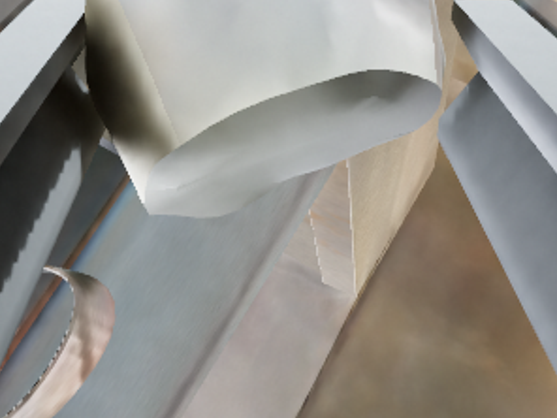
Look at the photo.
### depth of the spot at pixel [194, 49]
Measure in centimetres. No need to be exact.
Approximately 9 cm.

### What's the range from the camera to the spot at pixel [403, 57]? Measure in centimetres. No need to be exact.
Approximately 10 cm.

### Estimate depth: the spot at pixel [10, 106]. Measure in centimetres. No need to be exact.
Approximately 7 cm.

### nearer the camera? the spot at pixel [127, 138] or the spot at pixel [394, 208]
The spot at pixel [127, 138].

